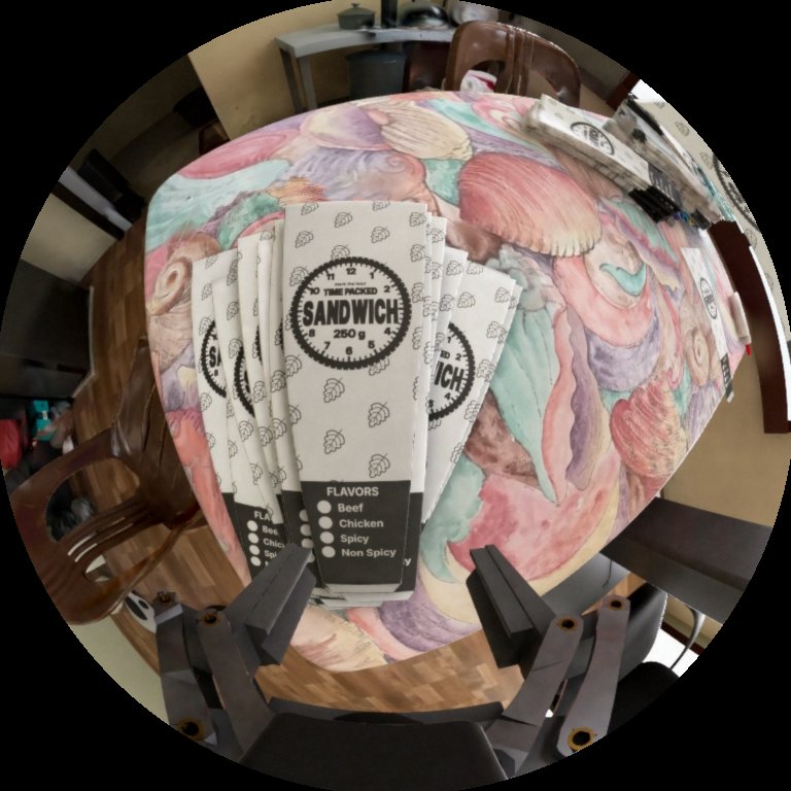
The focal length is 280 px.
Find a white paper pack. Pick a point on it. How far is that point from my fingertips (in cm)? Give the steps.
Where the fingertips would meet: pixel (390, 558), depth ≈ 12.1 cm
White paper pack: pixel (377, 323), depth ≈ 17.3 cm
Ahead = object depth - fingertip depth = 17.3 - 12.1 = 5.2 cm
Right of the fingertips ≈ -0.9 cm
Down from the fingertips ≈ -12.7 cm
Distance = √(ahead² + right² + down²) = √(5.2² + (-0.9)² + (-12.7)²) = 13.8 cm
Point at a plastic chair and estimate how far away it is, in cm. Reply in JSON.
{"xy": [139, 459], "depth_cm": 41.7}
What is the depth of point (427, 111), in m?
0.229
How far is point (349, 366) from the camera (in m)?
0.170
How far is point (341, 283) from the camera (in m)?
0.173
